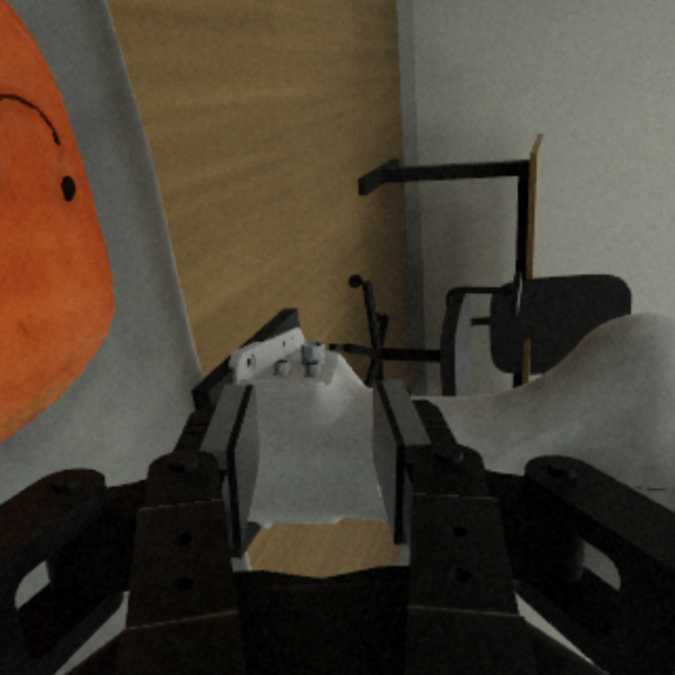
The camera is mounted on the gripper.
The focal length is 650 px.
Input: Work out which of the surface at column 99, row 290 and the surface at column 63, row 495 is closer to the camera.
Output: In the comparison between the surface at column 99, row 290 and the surface at column 63, row 495, the closer to the camera is the surface at column 63, row 495.
Input: Is the surface at column 154, row 131 located more distant from the camera compared to the surface at column 154, row 376?
Output: Yes
Input: Which lies at a shorter distance from the camera: the surface at column 432, row 537 or the surface at column 606, row 571?
Output: Of the two, the surface at column 432, row 537 and the surface at column 606, row 571, the one nearest the camera is the surface at column 432, row 537.
Input: Let me know the depth of the surface at column 673, row 351. A rough figure will do.
Output: Looking through the camera, the surface at column 673, row 351 is about 18 in away.
